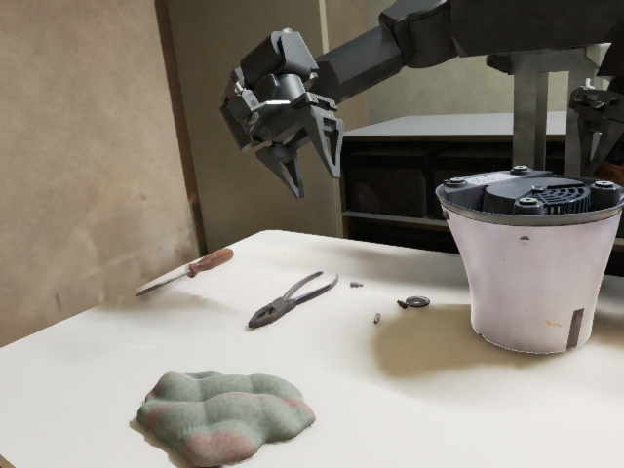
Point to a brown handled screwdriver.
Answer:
(191, 268)

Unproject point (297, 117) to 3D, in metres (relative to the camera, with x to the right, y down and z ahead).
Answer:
(-0.017, -0.139, 0.625)

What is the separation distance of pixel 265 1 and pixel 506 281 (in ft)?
5.72

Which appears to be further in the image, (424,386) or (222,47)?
(222,47)

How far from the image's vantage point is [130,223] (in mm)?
2369

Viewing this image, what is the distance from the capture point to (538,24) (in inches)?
31.59

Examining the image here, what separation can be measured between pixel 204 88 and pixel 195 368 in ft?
6.31

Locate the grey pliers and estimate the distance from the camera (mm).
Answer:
[270,317], 638 mm

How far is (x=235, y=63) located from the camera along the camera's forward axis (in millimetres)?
2131

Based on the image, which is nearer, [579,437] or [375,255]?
[579,437]

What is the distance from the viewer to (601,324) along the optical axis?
567 millimetres

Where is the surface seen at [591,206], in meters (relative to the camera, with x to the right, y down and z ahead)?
(0.272, -0.027, 0.509)

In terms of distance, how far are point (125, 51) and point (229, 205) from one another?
31.40 inches

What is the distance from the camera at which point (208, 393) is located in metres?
0.47

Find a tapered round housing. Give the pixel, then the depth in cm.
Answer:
[526,278], 49.2 cm

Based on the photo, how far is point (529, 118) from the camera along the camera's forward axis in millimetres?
973

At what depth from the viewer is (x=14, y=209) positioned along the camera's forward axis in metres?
1.97

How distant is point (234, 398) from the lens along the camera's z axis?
0.45 meters

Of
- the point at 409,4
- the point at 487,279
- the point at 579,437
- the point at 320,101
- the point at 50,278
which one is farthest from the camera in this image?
the point at 50,278

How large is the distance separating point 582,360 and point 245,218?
76.86 inches
